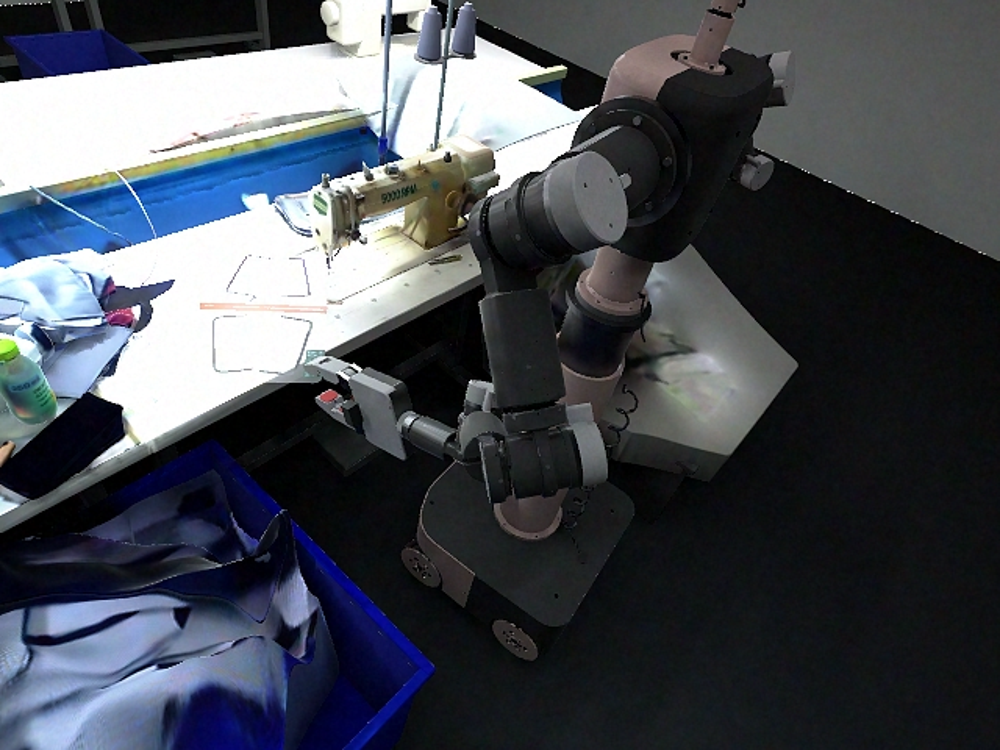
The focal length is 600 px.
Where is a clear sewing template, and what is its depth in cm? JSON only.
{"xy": [277, 291], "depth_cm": 134.3}
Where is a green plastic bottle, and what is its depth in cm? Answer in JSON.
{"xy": [35, 392], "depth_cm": 95.2}
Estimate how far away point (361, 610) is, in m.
1.036
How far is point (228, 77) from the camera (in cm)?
203.1
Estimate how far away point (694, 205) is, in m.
0.855
